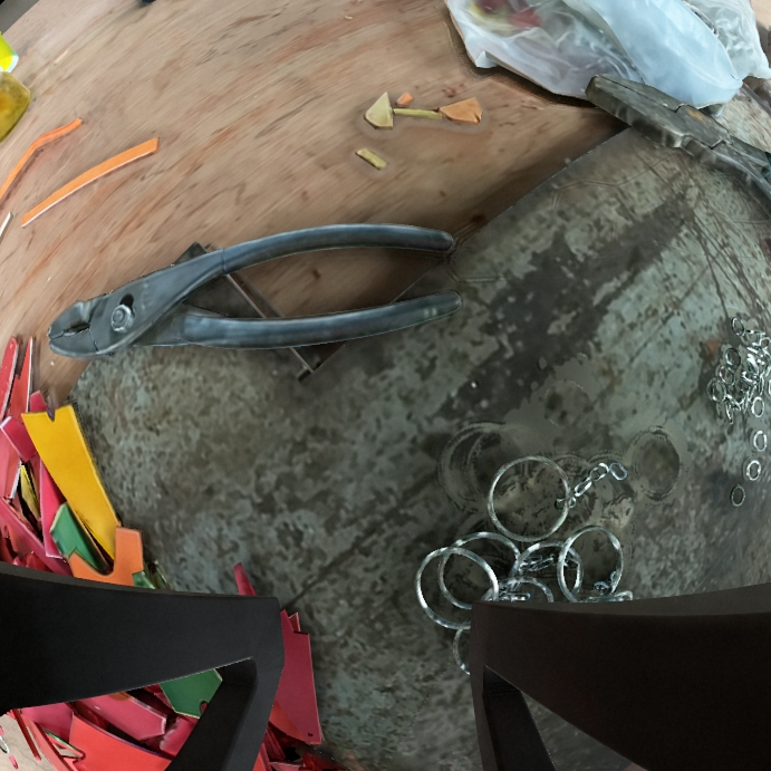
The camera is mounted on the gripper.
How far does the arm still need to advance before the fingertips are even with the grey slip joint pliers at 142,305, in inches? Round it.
2 in
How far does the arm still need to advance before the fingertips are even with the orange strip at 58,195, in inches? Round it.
3 in
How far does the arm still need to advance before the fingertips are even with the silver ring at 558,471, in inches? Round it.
2 in
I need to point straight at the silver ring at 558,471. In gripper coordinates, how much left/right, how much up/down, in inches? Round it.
2 in right, then 1 in up
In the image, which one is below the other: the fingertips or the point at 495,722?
the point at 495,722
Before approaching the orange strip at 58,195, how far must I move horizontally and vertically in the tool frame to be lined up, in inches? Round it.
8 in left, then 7 in up
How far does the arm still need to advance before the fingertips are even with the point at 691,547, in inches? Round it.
2 in
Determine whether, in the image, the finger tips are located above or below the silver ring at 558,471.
below
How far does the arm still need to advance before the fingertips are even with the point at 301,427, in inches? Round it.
2 in
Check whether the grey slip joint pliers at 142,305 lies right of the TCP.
no
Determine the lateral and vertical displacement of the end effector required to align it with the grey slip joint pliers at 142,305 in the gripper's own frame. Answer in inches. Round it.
3 in left, then 3 in up
